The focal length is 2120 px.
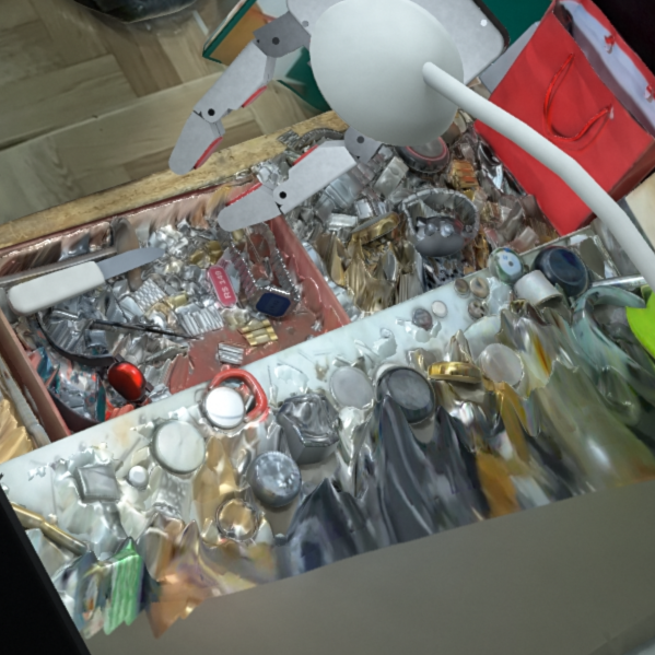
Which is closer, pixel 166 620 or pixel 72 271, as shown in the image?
pixel 166 620

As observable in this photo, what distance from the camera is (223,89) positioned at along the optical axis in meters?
1.66

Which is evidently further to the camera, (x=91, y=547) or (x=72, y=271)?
(x=72, y=271)

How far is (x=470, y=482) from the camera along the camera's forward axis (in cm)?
173.7

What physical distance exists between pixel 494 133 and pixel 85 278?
47.1 centimetres

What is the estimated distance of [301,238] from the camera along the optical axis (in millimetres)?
1892

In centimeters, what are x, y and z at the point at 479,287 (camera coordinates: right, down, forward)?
(13.3, -3.5, 184.9)

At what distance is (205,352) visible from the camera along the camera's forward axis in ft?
5.84

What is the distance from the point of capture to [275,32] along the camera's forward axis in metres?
1.64

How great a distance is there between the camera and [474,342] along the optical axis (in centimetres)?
181.7

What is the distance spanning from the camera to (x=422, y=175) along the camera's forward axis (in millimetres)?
1973

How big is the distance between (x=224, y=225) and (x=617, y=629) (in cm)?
46.6

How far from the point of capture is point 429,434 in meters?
1.73

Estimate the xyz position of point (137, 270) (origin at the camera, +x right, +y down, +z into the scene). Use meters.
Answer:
(-0.160, -0.048, 1.778)

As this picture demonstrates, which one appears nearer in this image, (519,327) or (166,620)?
(166,620)

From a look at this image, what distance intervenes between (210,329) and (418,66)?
1.491 ft

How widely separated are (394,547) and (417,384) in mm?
136
